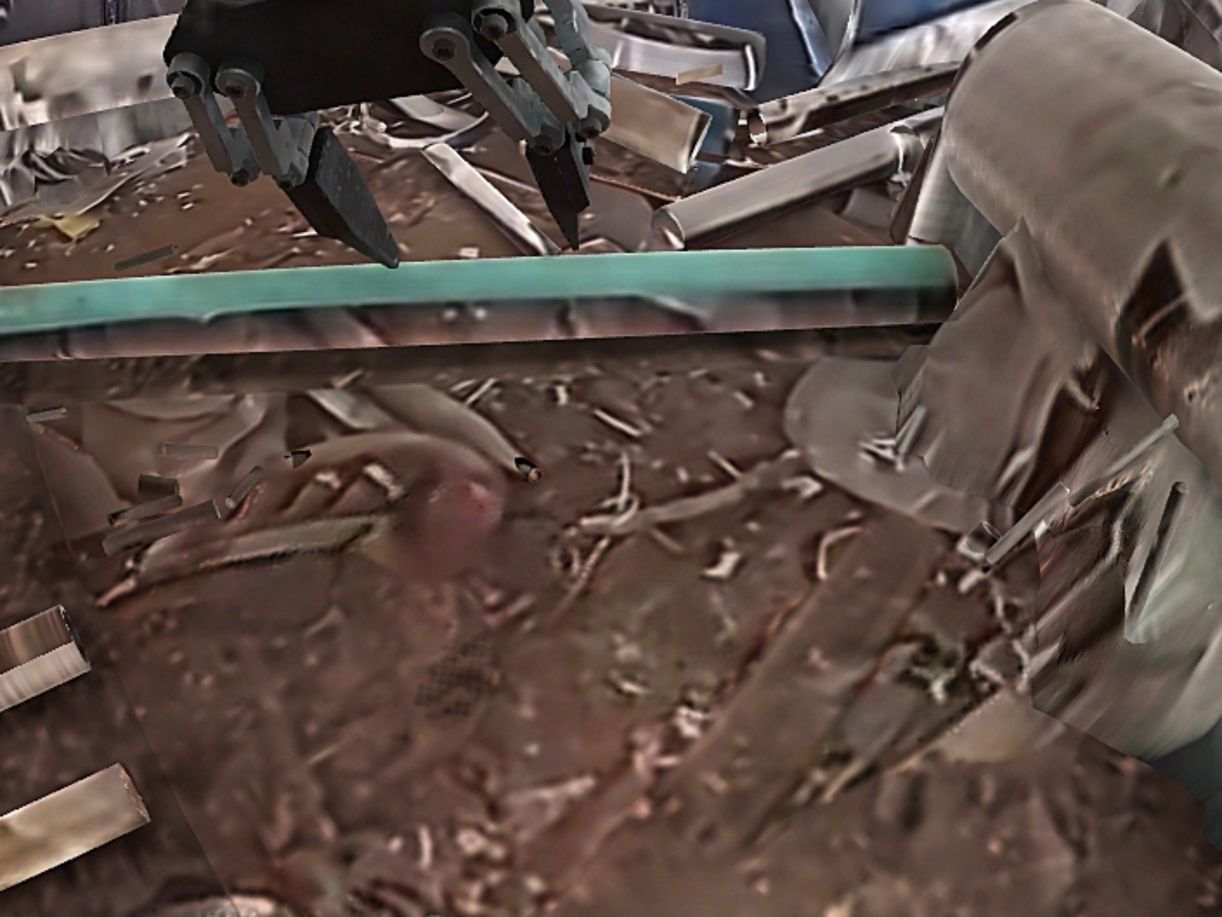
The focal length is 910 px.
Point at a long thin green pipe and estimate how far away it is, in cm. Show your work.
Pixel: (768, 288)
Opposite edges: (338, 265), (342, 348)
Span in the image = √((342 − 338)² + (348 − 265)²) = 83 px
Actual span ≈ 3.1 cm
Distance from the camera = focal length × actual span / span in the image = 910 × 3.1 / 83 = 34.0 cm
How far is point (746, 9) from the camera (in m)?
0.550
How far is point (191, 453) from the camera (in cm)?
29.2
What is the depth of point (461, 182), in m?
0.435
